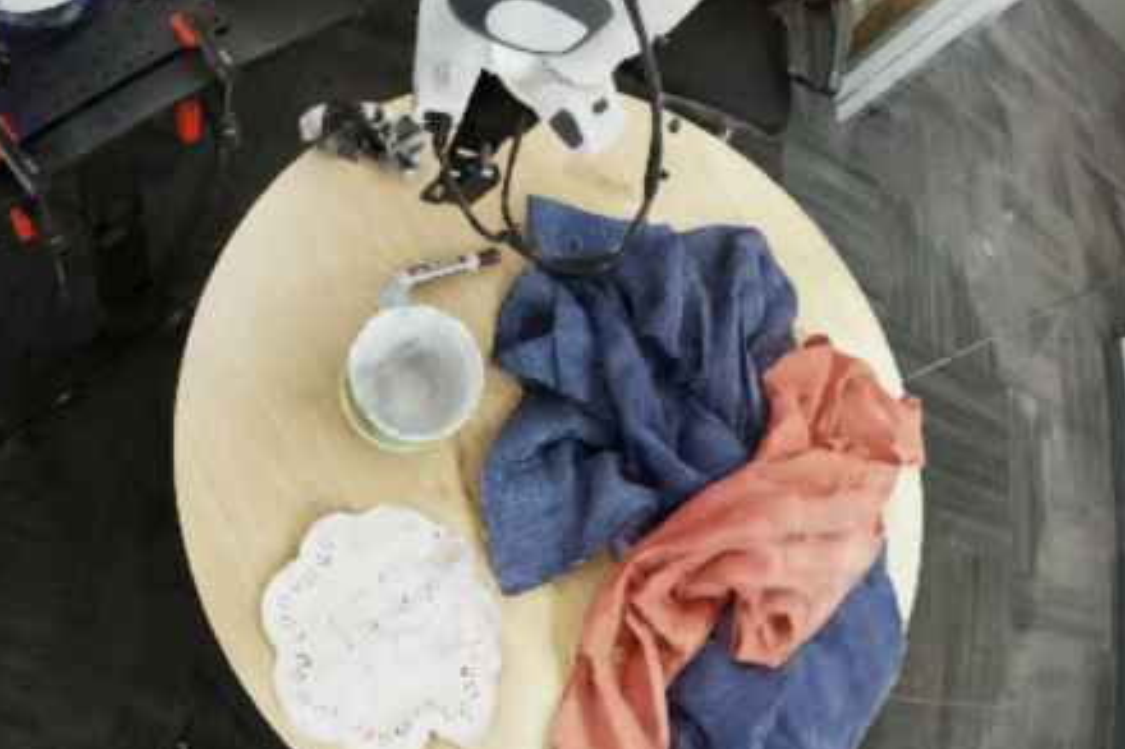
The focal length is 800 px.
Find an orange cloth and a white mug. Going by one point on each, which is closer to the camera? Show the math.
Orange cloth: at (809, 469), depth ≈ 81.4 cm
White mug: at (392, 405), depth ≈ 73.3 cm
Compare the depths: 73.3 < 81.4
Closer: white mug
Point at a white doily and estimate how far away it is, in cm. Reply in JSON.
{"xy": [349, 686], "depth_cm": 64.0}
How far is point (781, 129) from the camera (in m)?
1.47
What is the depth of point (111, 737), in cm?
109.1
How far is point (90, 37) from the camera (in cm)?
60.7
